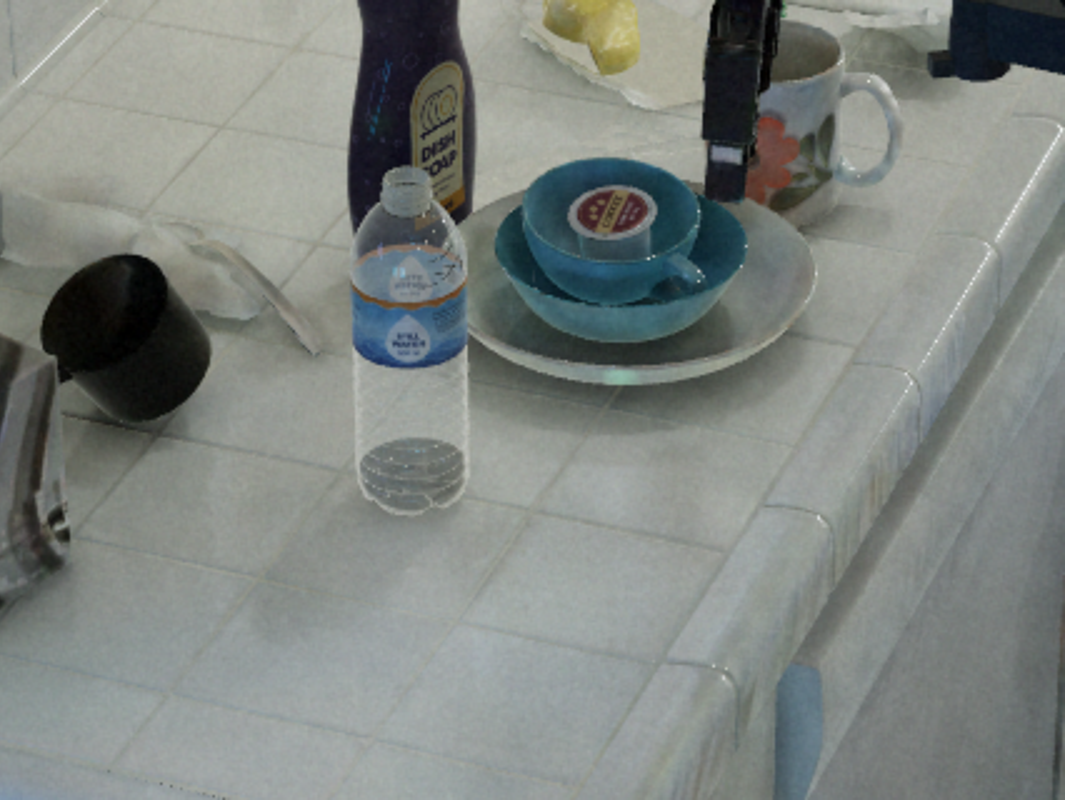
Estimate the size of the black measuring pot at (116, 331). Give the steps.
Actual size ~ 9.5 cm
Opposite edges: (72, 276), (174, 409)
Apparent size = sqrt((174 - 72)**2 + (409 - 276)**2) = 168 px
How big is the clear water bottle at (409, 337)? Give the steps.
Actual size ~ 19.2 cm
Opposite edges: (407, 167), (412, 514)
Apparent size = sqrt((412 - 407)**2 + (514 - 167)**2) = 347 px
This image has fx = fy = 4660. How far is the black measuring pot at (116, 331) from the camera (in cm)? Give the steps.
Distance from the camera = focal length * actual size / apparent size = 4660 * 9.5 / 168 = 263.5 cm
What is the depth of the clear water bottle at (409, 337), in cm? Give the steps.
Distance from the camera = focal length * actual size / apparent size = 4660 * 19.2 / 347 = 257.8 cm
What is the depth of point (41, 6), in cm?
294.4
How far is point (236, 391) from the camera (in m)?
2.623
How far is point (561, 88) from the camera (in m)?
2.922
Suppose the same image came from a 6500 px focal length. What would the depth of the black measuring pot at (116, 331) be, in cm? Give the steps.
Distance from the camera = focal length * actual size / apparent size = 6500 * 9.5 / 168 = 367.6 cm
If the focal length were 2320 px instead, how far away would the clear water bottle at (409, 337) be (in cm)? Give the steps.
Distance from the camera = focal length * actual size / apparent size = 2320 * 19.2 / 347 = 128.4 cm
